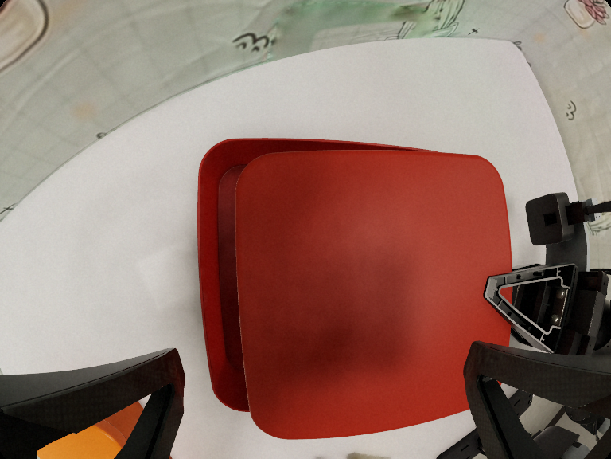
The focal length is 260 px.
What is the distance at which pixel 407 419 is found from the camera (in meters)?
0.127

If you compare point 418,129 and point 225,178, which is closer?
point 225,178

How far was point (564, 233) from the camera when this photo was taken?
5.36 inches

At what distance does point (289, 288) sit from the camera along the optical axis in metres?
0.138

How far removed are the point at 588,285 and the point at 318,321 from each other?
202mm

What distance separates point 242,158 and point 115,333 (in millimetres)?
196

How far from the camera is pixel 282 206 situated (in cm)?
14.3

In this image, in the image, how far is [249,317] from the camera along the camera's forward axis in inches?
5.35

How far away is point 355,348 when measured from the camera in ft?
0.439

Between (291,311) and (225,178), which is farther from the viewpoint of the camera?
(225,178)

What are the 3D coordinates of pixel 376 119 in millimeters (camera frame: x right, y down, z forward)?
(66, -102, 221)

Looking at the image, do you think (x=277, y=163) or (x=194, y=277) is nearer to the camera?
(x=277, y=163)

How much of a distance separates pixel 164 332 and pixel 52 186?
0.190 m

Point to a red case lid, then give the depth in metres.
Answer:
(395, 255), 0.139 metres

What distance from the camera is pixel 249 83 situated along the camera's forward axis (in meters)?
0.204

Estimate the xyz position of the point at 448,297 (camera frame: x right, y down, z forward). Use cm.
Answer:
(8.6, 4.1, 13.6)

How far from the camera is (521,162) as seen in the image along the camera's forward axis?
0.831 feet

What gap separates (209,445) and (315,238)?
0.249 metres
